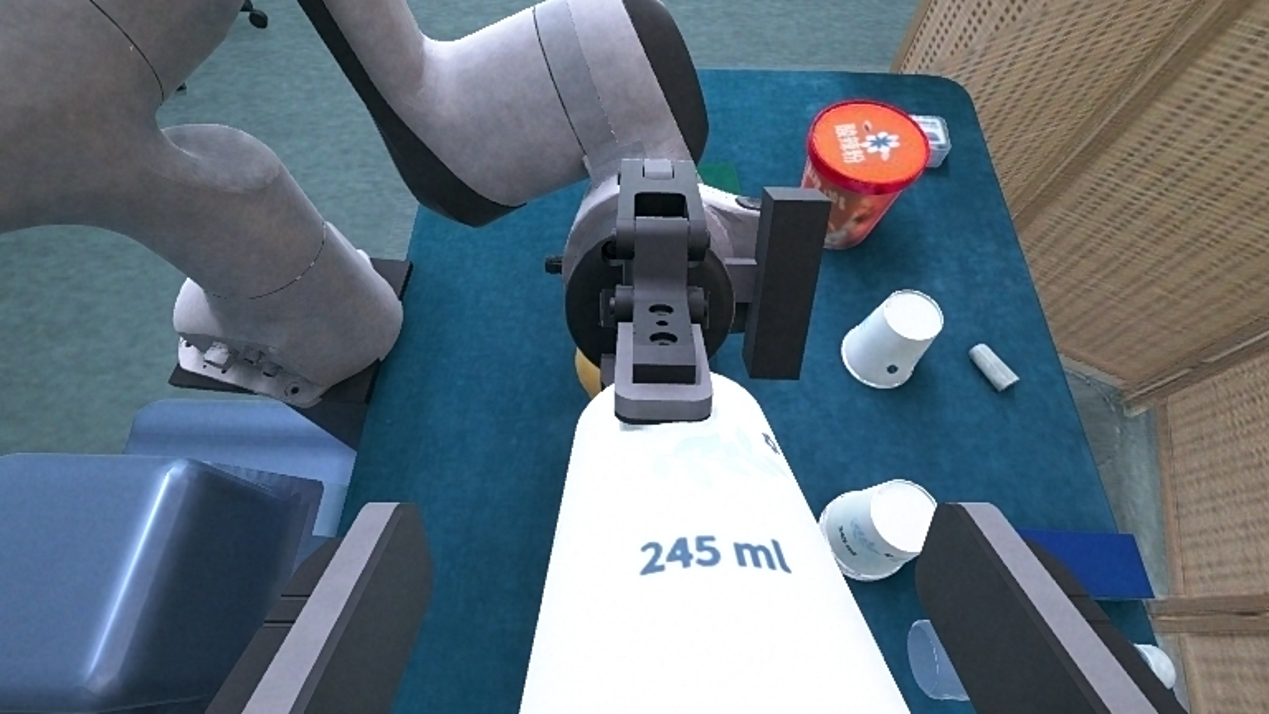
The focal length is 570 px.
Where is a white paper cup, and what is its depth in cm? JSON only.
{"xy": [912, 314], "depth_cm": 52.3}
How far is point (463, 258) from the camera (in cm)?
65.0
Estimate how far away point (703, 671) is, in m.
0.077
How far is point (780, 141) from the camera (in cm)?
73.4
